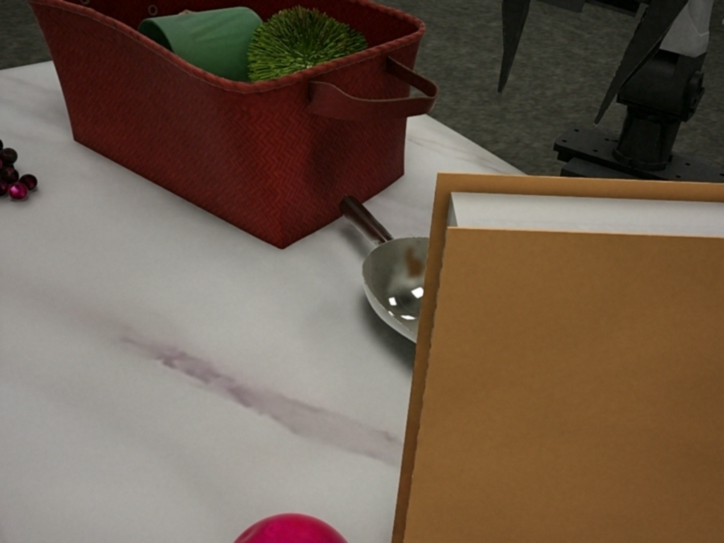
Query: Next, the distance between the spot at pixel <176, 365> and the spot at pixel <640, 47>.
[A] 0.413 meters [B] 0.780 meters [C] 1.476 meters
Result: A
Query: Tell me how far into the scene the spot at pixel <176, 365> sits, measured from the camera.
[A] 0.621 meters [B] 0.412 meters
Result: A
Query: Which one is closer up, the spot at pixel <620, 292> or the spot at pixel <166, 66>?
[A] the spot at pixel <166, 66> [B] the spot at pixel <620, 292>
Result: B
